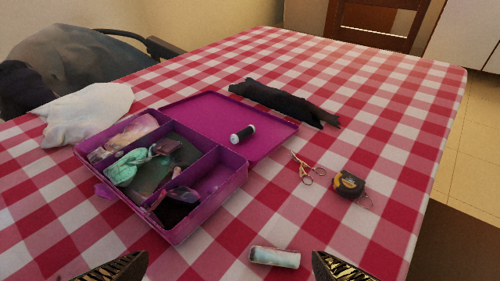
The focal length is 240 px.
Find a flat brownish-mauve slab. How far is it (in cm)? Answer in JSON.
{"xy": [167, 147], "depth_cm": 44.8}
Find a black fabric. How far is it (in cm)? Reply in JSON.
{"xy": [294, 102], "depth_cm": 60.1}
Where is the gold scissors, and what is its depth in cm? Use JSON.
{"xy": [294, 157], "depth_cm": 47.5}
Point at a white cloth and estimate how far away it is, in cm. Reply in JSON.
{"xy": [64, 114], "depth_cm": 59.2}
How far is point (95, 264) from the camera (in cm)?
32.9
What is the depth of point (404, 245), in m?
0.34
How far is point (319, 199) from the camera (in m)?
0.40
